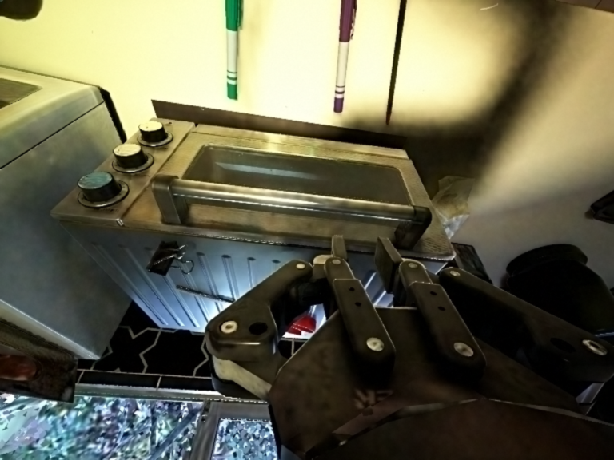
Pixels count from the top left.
The green marker near [231, 33] further away than the dark pencil near [391, 97]?
no
Camera-to-purple capped marker near [339, 97] range (m)?
0.364 m
How far is the black binder clip near [163, 264] from where the picture was taken (m)?
0.234 m
How far away from the viewer does the point at [59, 150] sit (m)?
0.312 m
Is distance camera to the point at [136, 357] smaller than 0.2 m?
no
Find the difference in distance from the camera, the point at [469, 262] versus the point at [360, 152]. Answer in m.
0.203 m
